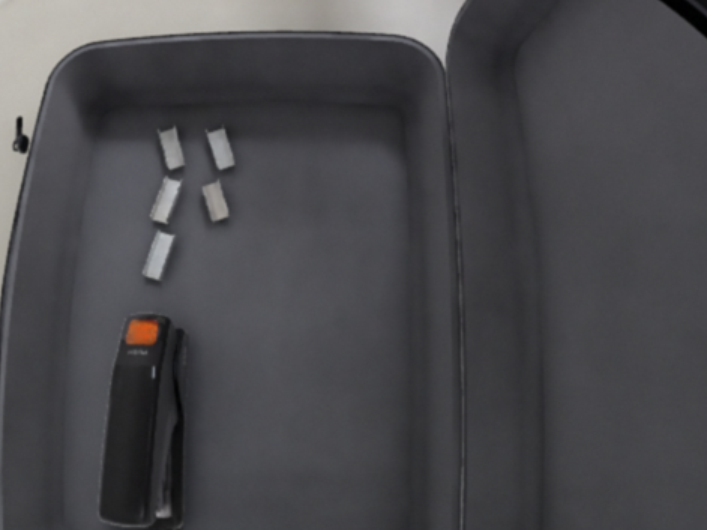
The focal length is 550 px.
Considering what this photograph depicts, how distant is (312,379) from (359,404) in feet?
0.112

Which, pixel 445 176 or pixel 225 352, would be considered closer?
pixel 445 176

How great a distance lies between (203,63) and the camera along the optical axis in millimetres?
363

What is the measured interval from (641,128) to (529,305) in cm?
11.9

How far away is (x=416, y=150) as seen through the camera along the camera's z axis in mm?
386

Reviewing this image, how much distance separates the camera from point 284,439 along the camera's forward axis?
1.096ft

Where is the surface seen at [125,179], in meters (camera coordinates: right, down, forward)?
(-0.165, -0.065, 0.375)

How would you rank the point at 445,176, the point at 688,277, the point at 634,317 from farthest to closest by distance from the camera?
1. the point at 445,176
2. the point at 634,317
3. the point at 688,277

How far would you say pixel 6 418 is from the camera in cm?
26.9

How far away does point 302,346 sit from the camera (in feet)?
1.152

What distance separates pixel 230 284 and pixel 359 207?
0.102m

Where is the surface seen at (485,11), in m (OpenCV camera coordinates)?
(0.081, -0.158, 0.311)

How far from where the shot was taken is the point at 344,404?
343mm

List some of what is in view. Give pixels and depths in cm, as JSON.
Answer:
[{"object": "black stapler", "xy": [135, 421], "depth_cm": 26.6}]

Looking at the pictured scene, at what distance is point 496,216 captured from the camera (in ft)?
1.024

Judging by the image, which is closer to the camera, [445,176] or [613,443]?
[613,443]

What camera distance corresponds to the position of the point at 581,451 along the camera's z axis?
241 mm

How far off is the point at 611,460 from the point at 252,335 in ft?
0.750
